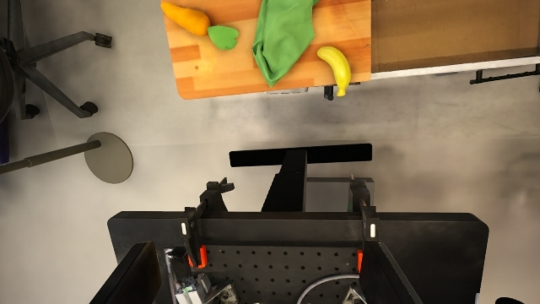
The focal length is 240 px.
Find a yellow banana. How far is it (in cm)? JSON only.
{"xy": [339, 69], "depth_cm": 43.1}
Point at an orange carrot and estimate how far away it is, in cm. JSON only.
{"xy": [191, 19], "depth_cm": 44.6}
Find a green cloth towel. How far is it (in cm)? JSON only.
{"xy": [282, 36], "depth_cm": 43.6}
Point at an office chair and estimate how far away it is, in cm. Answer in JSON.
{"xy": [22, 67], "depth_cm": 102.1}
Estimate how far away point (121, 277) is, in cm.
7.5
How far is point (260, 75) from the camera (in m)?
0.488
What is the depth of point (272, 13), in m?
0.424
